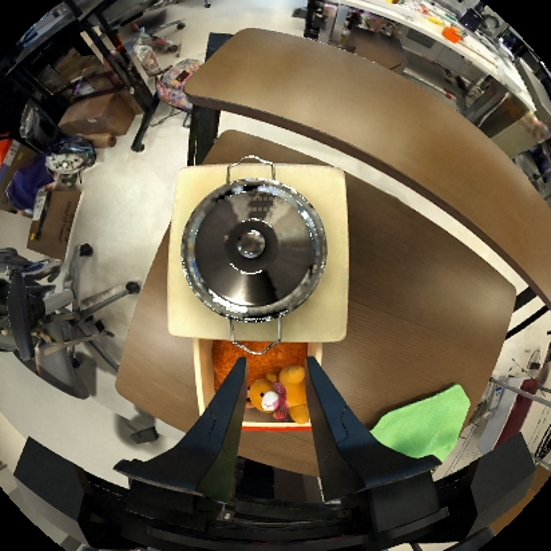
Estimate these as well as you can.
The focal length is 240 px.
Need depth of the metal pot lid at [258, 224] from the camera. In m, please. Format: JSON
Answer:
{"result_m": 0.155}
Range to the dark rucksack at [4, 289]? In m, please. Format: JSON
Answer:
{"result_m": 0.371}
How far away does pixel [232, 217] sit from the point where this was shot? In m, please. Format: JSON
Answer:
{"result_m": 0.156}
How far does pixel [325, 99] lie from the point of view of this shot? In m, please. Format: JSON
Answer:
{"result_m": 0.174}
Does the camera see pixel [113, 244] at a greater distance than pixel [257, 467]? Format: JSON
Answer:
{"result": true}
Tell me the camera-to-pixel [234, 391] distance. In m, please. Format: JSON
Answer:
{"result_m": 0.090}
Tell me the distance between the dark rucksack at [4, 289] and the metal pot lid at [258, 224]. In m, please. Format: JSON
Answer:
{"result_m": 0.831}
